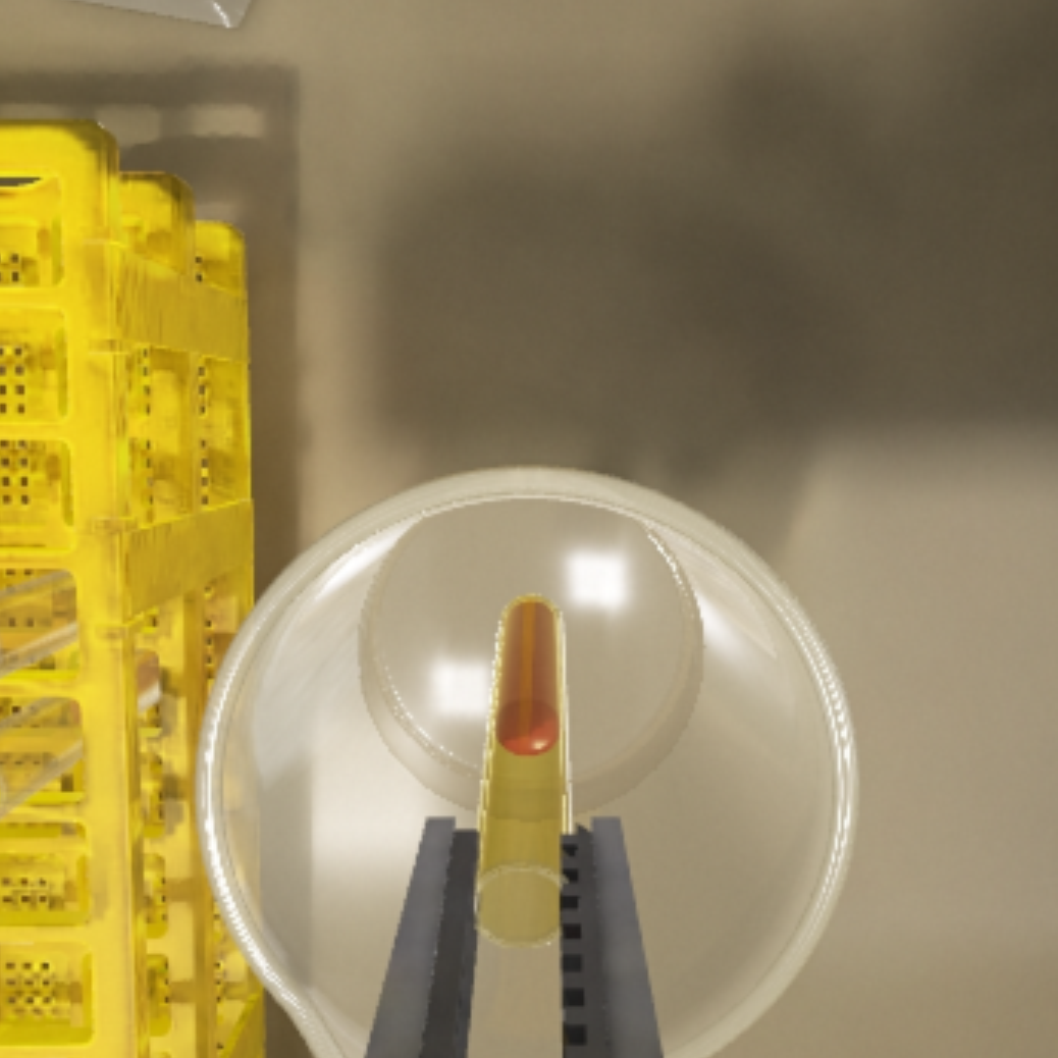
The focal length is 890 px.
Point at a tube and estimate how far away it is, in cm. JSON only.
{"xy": [536, 674], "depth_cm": 13.9}
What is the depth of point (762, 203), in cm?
19.8
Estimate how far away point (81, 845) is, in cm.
17.2
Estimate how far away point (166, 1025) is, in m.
0.18
